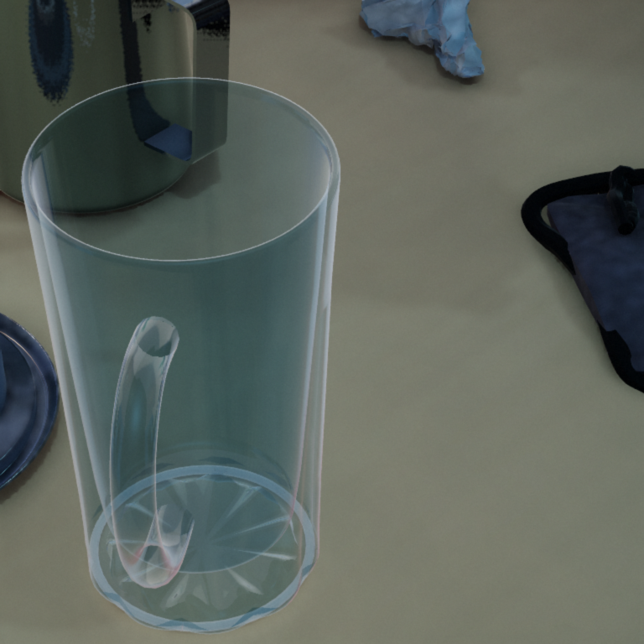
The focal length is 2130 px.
**Farther one, the clear glass mug located at (175, 197) or the spot at pixel (59, 17)?
a) the clear glass mug located at (175, 197)
b) the spot at pixel (59, 17)**
b)

**Farther one, the spot at pixel (640, 335) or the spot at pixel (438, 13)?
a) the spot at pixel (438, 13)
b) the spot at pixel (640, 335)**
a)

**What distance separates the spot at pixel (70, 53) from the camera?
a) 6.2 inches
b) 15.4 inches
c) 24.1 inches
d) 9.8 inches**
c)

**What's the distance between the spot at pixel (168, 43) and the clear glass mug located at (175, 197)?
a) 11.1 inches
b) 5.2 inches**
b)

